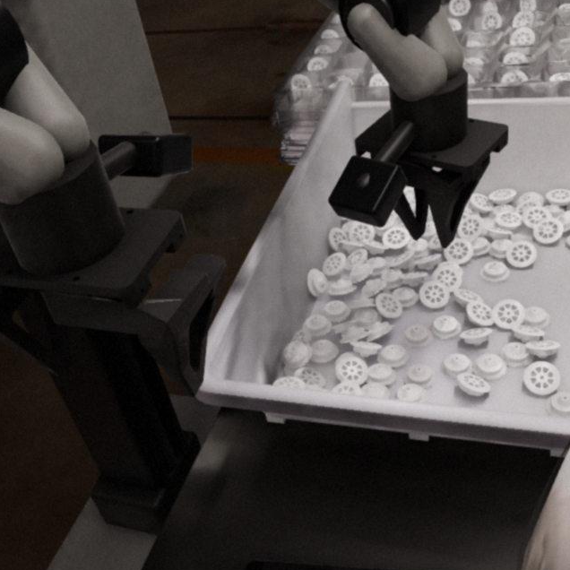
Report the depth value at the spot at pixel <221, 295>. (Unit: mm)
2008
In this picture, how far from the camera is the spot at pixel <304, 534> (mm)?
577
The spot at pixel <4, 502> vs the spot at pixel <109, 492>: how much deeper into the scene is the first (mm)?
390
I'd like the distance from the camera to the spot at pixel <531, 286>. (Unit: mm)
739
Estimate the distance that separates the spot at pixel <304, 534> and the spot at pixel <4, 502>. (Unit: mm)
1197
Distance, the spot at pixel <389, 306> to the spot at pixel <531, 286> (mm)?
134
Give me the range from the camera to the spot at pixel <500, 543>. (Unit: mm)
547
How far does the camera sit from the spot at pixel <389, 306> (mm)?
732
